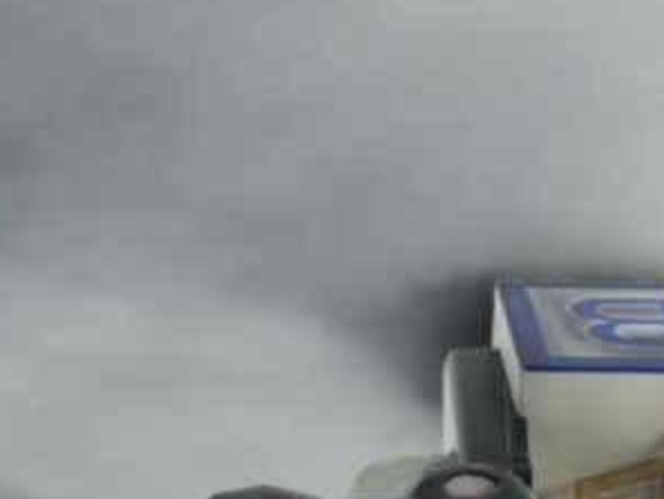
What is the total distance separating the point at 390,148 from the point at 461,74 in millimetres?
13

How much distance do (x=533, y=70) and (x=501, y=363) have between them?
39 millimetres

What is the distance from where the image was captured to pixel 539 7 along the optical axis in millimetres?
169

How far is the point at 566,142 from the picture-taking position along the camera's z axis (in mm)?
174

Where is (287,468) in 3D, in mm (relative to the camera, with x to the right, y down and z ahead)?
(-6, 31, 190)

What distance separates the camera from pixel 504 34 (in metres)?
0.170

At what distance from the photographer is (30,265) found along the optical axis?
0.181 m

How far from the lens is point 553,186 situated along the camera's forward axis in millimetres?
176

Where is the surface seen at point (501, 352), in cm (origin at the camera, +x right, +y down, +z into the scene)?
(2.1, 1.3, 16.2)

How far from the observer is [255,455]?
0.189 metres

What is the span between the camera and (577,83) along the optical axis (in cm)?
17.1

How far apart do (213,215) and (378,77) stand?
2.8cm

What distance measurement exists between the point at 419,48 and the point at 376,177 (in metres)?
0.018

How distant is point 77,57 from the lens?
6.77 inches

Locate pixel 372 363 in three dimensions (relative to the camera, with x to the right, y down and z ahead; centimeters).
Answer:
(0.6, 1.6, 18.4)

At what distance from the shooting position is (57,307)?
0.183 m
